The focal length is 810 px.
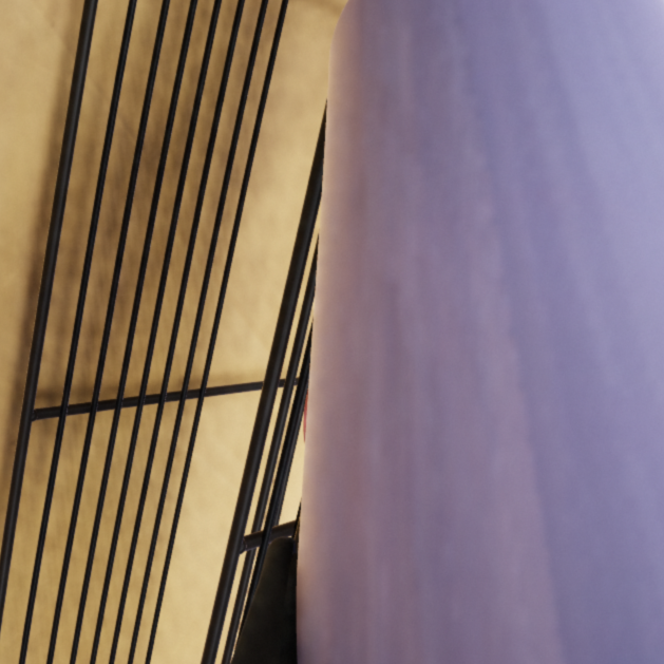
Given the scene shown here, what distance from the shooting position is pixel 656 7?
12.4cm

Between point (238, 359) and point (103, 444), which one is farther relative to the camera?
point (238, 359)

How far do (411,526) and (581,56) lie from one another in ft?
0.222

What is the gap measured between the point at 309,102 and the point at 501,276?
36.2 centimetres

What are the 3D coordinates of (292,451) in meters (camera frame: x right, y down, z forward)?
(-0.024, 0.074, 0.499)

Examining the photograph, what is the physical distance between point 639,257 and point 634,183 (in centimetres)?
1.1

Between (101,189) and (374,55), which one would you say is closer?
(374,55)

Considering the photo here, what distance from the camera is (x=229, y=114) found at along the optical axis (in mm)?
394

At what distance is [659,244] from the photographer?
9.2cm

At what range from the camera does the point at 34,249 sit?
33.5 centimetres

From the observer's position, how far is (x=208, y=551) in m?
0.489

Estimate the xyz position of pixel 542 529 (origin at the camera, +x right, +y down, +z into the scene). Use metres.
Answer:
(0.020, 0.019, 0.077)

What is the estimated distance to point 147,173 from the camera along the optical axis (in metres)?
0.367

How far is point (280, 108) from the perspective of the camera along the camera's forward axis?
16.48 inches

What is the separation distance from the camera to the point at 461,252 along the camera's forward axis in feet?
0.319

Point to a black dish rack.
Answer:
(240, 545)

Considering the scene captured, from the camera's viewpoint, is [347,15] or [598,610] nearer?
[598,610]

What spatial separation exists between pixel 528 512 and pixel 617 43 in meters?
0.070
